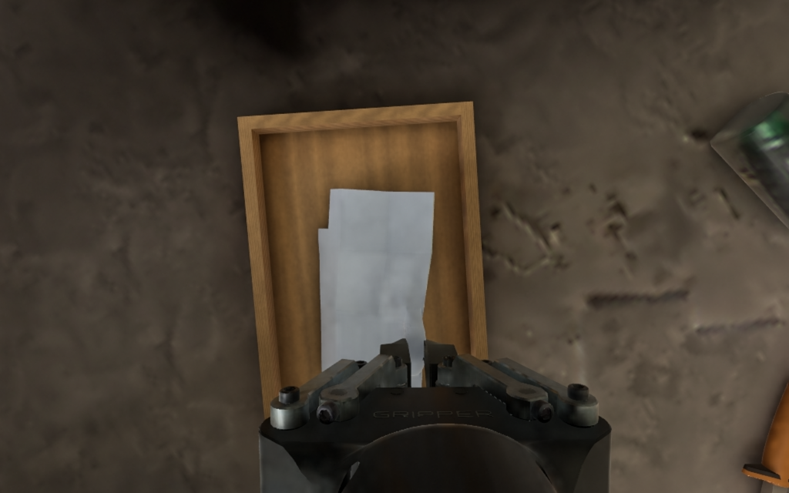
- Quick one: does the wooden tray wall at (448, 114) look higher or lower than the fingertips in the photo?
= higher
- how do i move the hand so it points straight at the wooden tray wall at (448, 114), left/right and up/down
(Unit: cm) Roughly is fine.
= right by 2, then up by 13
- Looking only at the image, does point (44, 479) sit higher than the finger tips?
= no
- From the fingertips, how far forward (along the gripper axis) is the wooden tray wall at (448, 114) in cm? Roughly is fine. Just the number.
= 5
